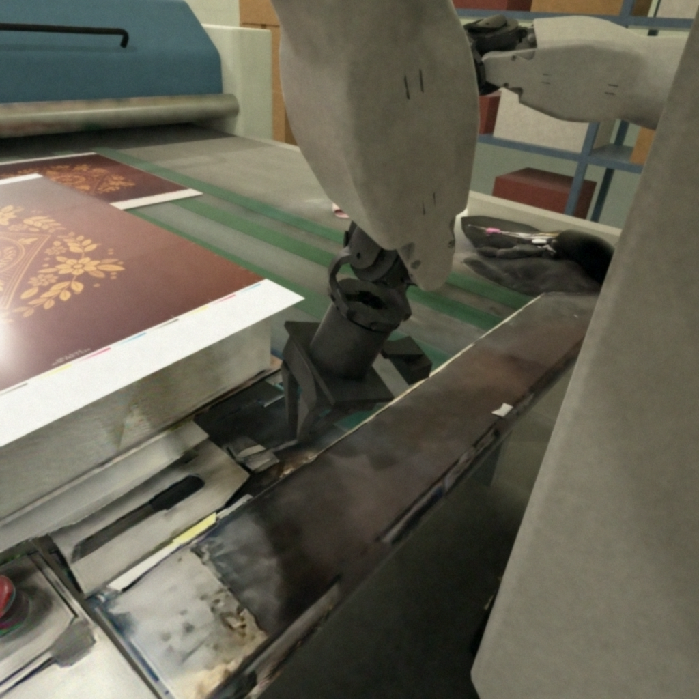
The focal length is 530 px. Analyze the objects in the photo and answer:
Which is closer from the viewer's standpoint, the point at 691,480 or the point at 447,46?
the point at 691,480

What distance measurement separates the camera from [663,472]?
183 mm

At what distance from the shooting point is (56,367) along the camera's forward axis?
368mm

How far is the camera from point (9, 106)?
1.344 m

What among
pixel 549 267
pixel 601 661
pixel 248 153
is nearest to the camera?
pixel 601 661

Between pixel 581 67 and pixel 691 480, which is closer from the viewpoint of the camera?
pixel 691 480

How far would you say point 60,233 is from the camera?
1.823 feet

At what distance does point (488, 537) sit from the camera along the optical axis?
1.519m

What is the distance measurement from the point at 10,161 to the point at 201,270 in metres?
1.233

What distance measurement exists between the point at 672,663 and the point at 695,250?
165 mm

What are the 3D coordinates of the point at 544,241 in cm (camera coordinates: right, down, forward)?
(36.0, -19.9, 97.3)

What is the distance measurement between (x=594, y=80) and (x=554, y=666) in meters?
0.602

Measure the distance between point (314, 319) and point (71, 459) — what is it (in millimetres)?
400

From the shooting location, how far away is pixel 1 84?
1.367 metres

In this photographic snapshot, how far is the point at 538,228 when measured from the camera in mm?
1183

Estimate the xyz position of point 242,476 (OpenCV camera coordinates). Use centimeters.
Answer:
(-9.8, 11.6, 48.1)

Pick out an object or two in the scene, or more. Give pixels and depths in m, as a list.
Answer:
- black bag [560,250]: 0.934 m

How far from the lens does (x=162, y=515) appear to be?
439mm
